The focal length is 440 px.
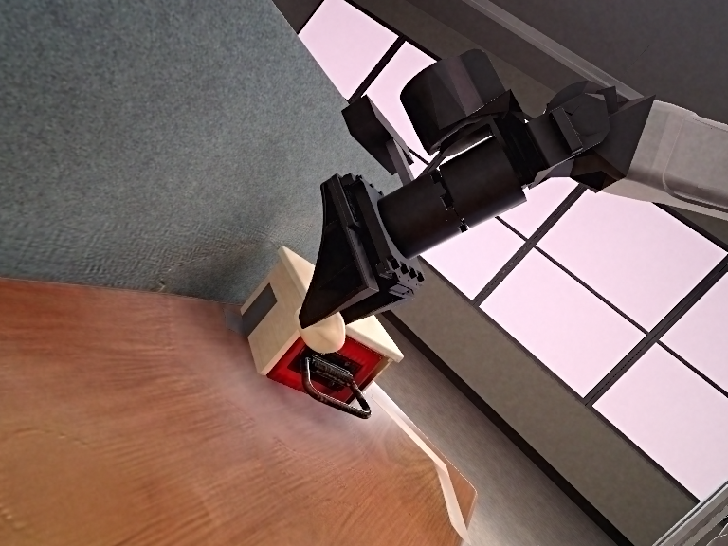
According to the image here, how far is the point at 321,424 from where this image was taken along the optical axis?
478 millimetres

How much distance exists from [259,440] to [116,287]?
207 millimetres

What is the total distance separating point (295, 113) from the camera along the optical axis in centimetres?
44.4

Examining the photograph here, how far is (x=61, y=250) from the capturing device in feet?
1.180

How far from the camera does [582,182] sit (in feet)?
1.169

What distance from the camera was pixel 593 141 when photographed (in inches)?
11.55

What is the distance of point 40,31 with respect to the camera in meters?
0.253

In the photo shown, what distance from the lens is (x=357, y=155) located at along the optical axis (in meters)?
0.579

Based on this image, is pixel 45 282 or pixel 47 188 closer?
pixel 47 188

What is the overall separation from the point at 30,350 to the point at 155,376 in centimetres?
8.9

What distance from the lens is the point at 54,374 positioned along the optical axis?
28.6cm

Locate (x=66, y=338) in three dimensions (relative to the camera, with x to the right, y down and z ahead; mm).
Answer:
(-215, 48, 319)

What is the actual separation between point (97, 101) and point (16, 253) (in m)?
0.135

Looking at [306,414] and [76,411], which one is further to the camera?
[306,414]

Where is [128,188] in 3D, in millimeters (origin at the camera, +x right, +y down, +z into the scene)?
(-195, -70, 365)

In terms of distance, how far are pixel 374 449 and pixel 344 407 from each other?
101 millimetres

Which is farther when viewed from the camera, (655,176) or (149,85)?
(149,85)
